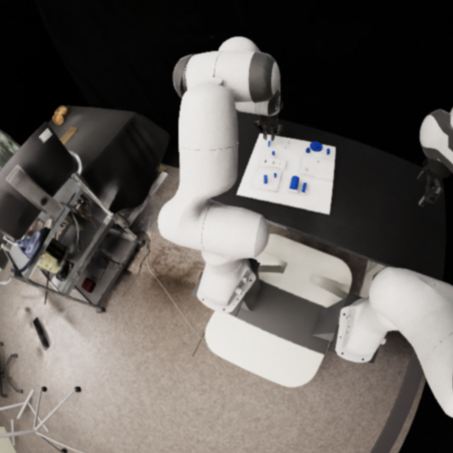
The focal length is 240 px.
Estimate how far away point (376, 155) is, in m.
1.011
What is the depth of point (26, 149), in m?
0.761
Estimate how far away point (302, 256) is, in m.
1.326
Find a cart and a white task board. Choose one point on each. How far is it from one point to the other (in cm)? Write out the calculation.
Cart: pixel (39, 161), depth ~ 84.2 cm
White task board: pixel (321, 166), depth ~ 98.3 cm
Gap in the image plane ~ 132.2 cm
Depth gap = 98.3 - 84.2 = 14.1 cm
Straight-line distance = sqrt(gap in the image plane**2 + depth gap**2) = sqrt(132.2**2 + 14.1**2) = 132.9 cm
